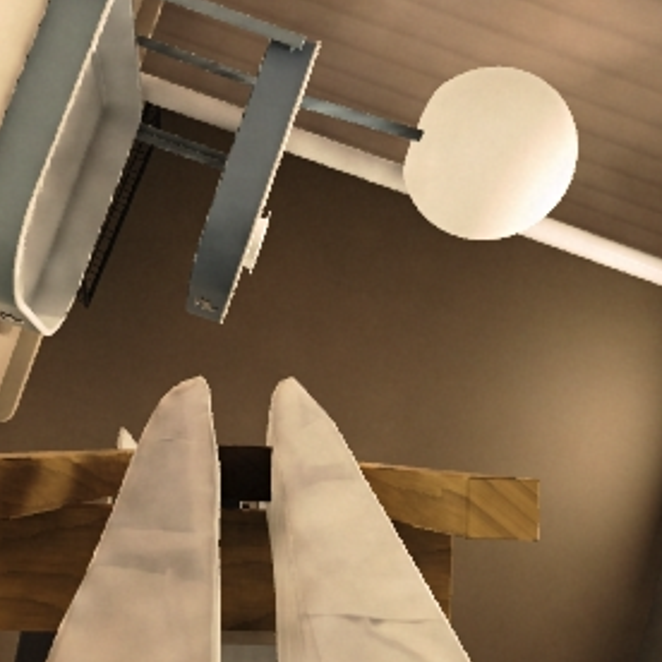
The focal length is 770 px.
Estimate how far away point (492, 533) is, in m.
0.11
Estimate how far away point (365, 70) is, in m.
1.20
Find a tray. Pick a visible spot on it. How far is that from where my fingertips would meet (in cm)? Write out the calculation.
Where the fingertips would meet: at (225, 415), depth ≈ 12.8 cm
Tray: at (61, 209), depth ≈ 102.7 cm
Ahead = object depth − fingertip depth = 102.7 − 12.8 = 89.9 cm
Right of the fingertips ≈ -21.7 cm
Down from the fingertips ≈ -25.4 cm
Straight-line distance = √(ahead² + right² + down²) = √(89.9² + (-21.7)² + (-25.4)²) = 95.9 cm
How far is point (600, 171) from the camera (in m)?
1.25
